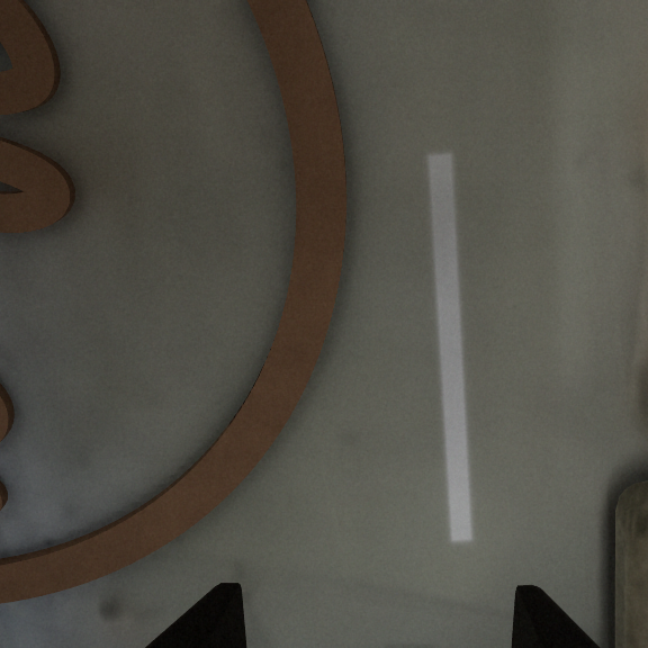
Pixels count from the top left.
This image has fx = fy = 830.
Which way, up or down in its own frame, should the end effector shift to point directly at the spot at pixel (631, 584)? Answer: down
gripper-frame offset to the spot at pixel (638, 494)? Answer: 5.4 centimetres to the right, 2.1 centimetres down and 6.1 centimetres forward
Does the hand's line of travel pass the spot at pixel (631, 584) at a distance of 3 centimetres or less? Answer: no
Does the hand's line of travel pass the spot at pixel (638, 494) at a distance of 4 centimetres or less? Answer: no
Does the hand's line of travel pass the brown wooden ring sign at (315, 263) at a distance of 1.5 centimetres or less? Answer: no
